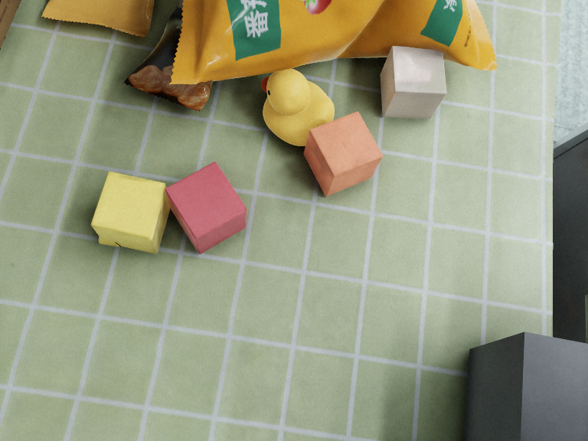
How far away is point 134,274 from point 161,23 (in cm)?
18.5

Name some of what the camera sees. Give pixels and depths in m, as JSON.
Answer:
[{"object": "yellow rubber duck", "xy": [285, 88], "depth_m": 0.367}, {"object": "orange block", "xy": [344, 138], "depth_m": 0.367}, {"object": "yellow cube", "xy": [119, 211], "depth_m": 0.338}, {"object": "pink cube", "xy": [194, 202], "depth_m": 0.344}, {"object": "light grey cube", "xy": [424, 70], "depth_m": 0.389}]

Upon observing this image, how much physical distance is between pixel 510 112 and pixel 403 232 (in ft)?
0.41

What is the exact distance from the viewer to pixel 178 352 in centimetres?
34.9

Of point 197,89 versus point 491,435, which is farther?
point 197,89

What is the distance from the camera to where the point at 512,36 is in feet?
1.47

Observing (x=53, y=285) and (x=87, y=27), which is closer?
(x=53, y=285)

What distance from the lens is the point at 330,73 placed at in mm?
424

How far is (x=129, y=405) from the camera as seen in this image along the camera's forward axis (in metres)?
0.34

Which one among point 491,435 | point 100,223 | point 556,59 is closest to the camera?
point 491,435

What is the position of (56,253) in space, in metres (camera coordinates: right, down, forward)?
(-0.147, 0.020, 0.362)

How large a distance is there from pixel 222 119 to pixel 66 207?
11.7 cm

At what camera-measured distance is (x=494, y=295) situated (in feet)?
1.25

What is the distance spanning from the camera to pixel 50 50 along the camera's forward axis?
408 millimetres

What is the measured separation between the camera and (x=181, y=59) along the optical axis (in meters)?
0.33

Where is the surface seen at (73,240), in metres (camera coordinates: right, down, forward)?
(-0.137, 0.013, 0.366)

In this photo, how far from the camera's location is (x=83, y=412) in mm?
333

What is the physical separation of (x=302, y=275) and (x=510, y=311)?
0.14m
